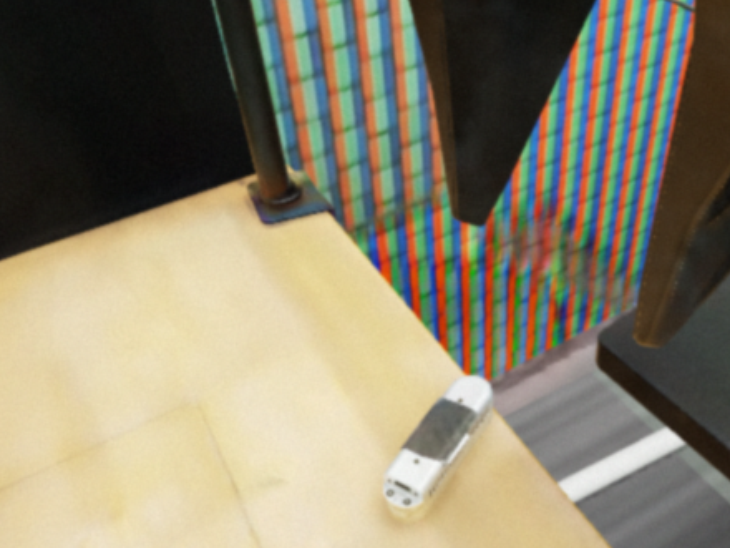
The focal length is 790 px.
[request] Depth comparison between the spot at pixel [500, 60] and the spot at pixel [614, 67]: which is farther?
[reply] the spot at pixel [614, 67]
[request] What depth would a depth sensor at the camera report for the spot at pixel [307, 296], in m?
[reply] 0.529 m
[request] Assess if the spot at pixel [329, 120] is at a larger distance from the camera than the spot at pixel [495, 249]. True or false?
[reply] false
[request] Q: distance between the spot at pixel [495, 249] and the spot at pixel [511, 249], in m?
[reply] 0.032 m
